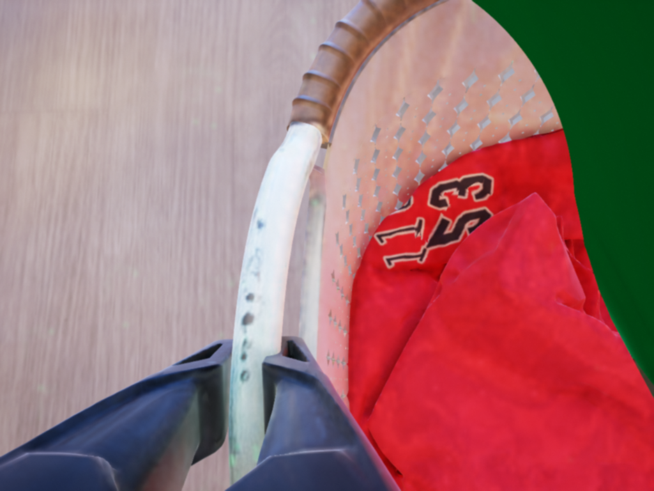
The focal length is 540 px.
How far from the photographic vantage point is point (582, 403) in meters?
0.19

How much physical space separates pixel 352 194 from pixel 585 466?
0.12m

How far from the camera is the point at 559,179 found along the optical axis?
0.727ft

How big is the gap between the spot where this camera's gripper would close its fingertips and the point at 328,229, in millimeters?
44

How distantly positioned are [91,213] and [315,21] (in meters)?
0.18

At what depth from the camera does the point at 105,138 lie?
12.73 inches

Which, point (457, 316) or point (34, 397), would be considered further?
point (34, 397)

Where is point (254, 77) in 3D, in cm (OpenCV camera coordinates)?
(-4.5, -10.4, 33.4)

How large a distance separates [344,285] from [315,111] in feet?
0.30

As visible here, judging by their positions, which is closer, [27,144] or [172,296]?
[172,296]

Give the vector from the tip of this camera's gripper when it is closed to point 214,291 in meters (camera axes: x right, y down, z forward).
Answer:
(-0.049, 0.005, 0.185)

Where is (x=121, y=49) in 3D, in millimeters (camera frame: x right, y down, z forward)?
(-129, -122, 338)

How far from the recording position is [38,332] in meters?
0.29

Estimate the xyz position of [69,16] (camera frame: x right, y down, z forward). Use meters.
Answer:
(-0.164, -0.145, 0.344)

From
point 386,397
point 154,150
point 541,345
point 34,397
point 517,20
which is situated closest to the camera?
point 517,20

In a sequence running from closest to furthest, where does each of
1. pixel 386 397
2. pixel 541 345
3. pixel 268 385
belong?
1. pixel 268 385
2. pixel 541 345
3. pixel 386 397

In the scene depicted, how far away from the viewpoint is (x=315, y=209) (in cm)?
13.9

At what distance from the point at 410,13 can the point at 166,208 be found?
0.691 ft

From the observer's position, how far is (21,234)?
30.8cm

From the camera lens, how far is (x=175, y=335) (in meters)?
0.29

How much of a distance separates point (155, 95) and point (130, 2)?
0.07m

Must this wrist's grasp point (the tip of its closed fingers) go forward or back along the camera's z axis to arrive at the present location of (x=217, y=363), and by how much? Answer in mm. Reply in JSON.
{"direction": "back", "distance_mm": 24}

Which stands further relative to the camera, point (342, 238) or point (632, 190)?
point (342, 238)

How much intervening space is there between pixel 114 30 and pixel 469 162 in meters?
0.24

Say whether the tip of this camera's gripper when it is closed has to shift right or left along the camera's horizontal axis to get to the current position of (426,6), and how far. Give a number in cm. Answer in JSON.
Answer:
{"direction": "right", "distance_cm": 3.9}

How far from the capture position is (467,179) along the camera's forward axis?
9.34 inches

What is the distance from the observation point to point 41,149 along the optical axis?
1.054 ft
